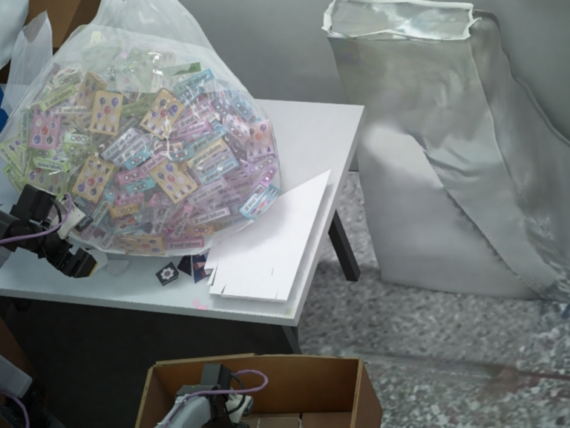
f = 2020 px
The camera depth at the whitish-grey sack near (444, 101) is 4.7 metres.
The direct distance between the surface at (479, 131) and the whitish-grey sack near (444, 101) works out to 0.1 metres.
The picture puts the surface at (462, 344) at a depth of 5.0 metres.
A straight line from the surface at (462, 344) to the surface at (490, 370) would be 0.1 metres long.
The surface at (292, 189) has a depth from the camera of 4.6 metres.
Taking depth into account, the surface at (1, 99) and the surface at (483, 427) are 1.4 metres apart.
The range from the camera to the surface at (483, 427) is 4.9 metres.
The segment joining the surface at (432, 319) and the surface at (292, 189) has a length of 0.7 metres.
